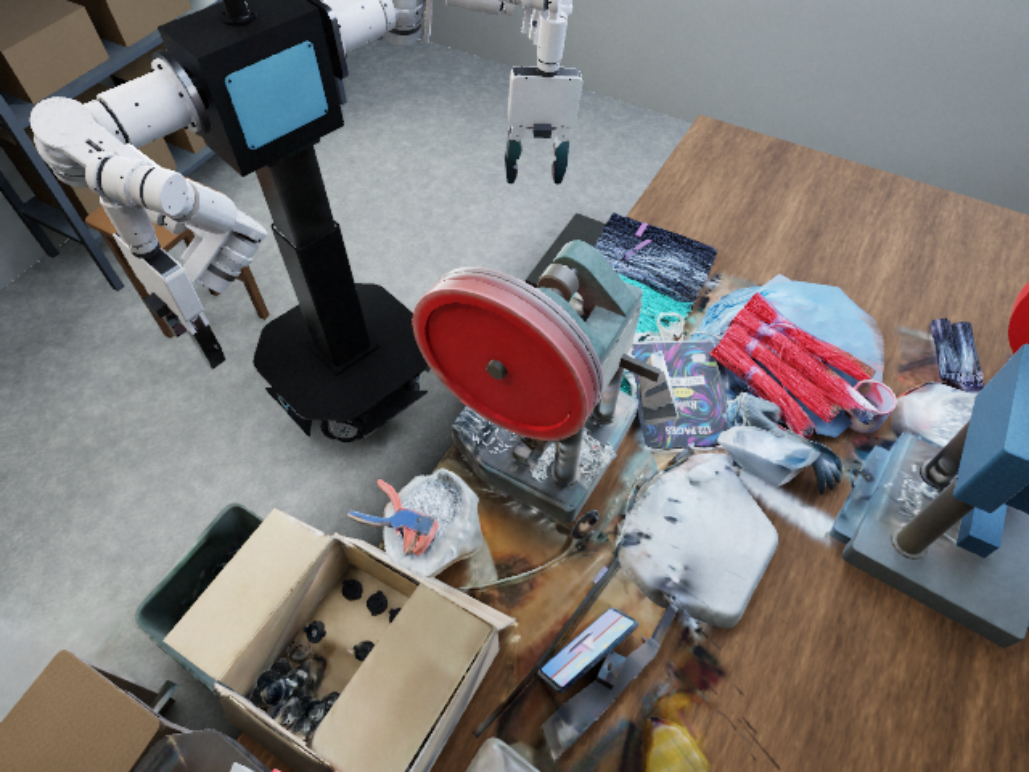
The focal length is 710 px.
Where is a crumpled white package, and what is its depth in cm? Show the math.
Pixel: (775, 454)
Edges: (754, 475), (774, 434)
Size in the image = sqrt((774 - 754)^2 + (475 - 434)^2) = 46 px
Actual size ≈ 9.5 cm
Distance = focal length * actual size / size in the image = 710 * 9.5 / 46 = 146.6 cm
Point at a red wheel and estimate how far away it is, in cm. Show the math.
Pixel: (513, 333)
Edges: (431, 287), (587, 417)
Size in the image = sqrt((587 - 431)^2 + (417 - 287)^2) = 203 px
Actual size ≈ 27.4 cm
Distance = focal length * actual size / size in the image = 710 * 27.4 / 203 = 95.8 cm
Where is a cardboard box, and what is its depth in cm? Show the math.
Pixel: (309, 566)
Edges: (210, 584), (456, 724)
Size in the image = sqrt((456 - 210)^2 + (724 - 584)^2) = 283 px
Actual size ≈ 46.1 cm
Distance = focal length * actual size / size in the image = 710 * 46.1 / 283 = 115.7 cm
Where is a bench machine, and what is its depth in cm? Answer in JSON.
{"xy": [595, 295], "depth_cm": 112.9}
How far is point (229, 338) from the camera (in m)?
2.723
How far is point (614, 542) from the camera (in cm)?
134.3
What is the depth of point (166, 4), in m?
2.596
